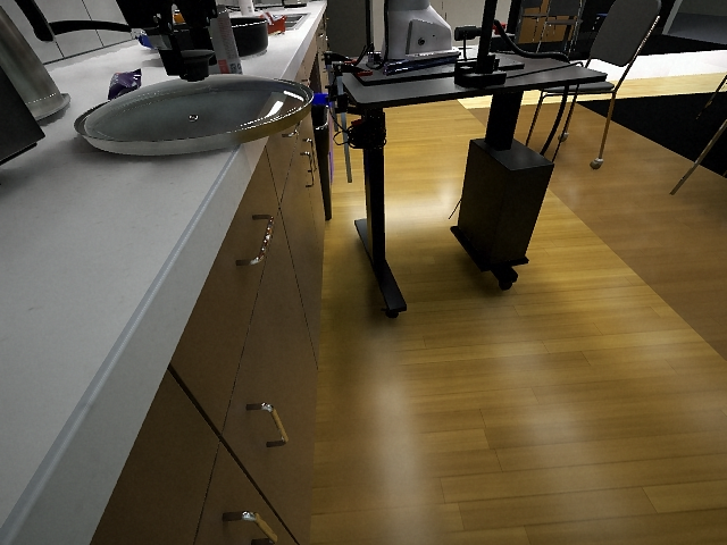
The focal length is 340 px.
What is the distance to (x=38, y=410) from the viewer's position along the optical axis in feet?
0.438

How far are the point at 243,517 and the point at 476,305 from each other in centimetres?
116.0

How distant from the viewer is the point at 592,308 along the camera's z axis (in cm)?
129.0

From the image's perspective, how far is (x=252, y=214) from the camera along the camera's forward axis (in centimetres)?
47.3

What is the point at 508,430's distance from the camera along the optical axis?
0.960 metres

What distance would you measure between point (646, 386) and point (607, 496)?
399mm

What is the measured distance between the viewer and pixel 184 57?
1.214 ft

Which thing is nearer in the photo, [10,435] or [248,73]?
[10,435]

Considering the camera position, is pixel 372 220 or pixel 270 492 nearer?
pixel 270 492

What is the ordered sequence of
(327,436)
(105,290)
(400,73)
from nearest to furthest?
(105,290), (400,73), (327,436)

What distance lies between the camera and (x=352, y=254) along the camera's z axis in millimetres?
1611

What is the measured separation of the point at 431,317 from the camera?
4.241ft

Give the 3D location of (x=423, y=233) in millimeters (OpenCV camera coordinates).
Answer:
(302, -199, 1719)

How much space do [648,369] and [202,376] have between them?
1.332m

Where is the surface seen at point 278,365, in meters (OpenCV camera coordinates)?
(-0.138, 0.151, 0.555)

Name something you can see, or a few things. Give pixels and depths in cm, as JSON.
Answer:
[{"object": "cabinet door", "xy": [283, 417], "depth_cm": 55.9}, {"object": "glass pan lid", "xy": [141, 127], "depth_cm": 33.5}]

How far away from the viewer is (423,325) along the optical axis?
4.150 ft

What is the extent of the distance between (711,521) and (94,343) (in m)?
1.244
